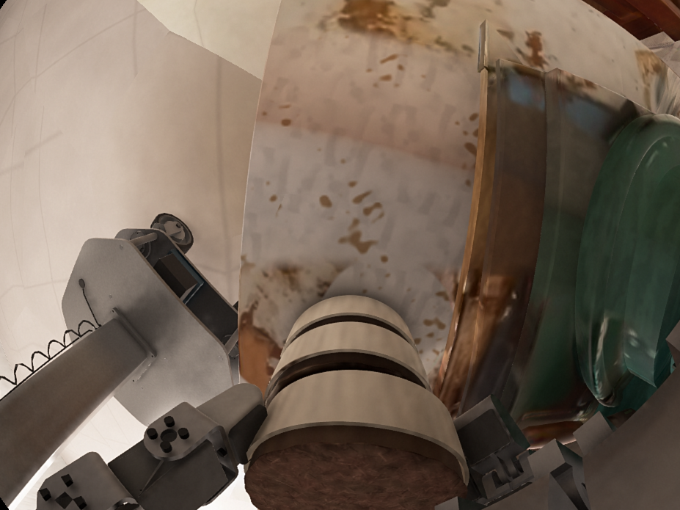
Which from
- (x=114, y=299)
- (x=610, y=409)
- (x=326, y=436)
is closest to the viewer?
(x=326, y=436)

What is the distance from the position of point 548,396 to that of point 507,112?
0.211 m

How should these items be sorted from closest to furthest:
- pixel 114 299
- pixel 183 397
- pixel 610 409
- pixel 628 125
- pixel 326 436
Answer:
1. pixel 326 436
2. pixel 628 125
3. pixel 610 409
4. pixel 114 299
5. pixel 183 397

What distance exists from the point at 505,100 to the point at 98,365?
825 mm

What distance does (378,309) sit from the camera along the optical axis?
186mm

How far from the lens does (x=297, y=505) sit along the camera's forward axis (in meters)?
0.089

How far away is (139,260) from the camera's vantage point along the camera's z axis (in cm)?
59.0

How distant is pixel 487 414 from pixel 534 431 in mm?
123

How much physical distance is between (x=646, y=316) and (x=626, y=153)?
3.97 inches

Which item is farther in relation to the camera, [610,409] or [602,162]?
[610,409]

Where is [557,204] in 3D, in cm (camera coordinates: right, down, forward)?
(13.0, -3.1, 14.3)

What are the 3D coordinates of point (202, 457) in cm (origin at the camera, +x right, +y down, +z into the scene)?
(-4.7, 6.8, 7.6)

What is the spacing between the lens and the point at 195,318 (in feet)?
2.036

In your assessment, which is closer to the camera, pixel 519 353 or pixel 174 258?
pixel 519 353

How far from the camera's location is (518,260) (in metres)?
0.171

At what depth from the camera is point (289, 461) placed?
0.081m

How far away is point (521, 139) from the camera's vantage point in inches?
5.98

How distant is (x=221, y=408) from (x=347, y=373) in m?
0.052

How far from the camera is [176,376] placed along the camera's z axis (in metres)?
0.667

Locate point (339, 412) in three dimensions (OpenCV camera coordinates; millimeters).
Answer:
(-1, 52, 89)

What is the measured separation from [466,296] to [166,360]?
760mm

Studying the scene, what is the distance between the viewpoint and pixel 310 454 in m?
0.079
